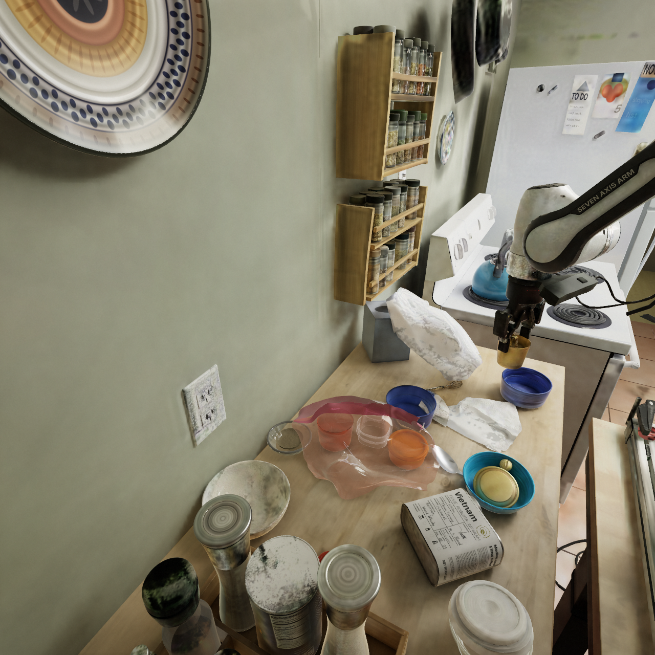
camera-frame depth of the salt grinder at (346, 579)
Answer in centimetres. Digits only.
39.2
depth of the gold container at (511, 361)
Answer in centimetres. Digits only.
89.7
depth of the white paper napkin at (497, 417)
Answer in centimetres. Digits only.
87.3
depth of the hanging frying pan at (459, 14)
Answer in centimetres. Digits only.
94.1
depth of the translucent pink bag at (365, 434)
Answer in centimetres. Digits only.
74.0
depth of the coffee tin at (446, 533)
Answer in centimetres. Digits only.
58.1
